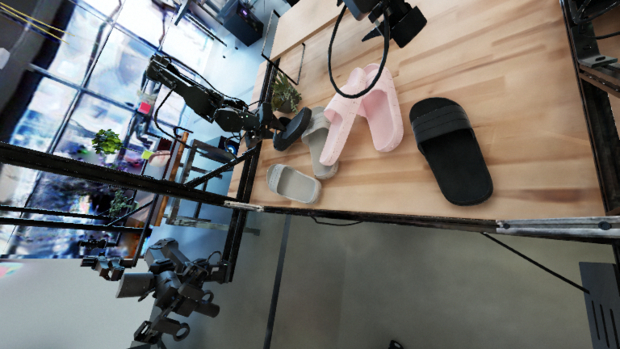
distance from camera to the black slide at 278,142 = 70.2 centimetres
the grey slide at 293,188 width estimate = 8.9 centimetres
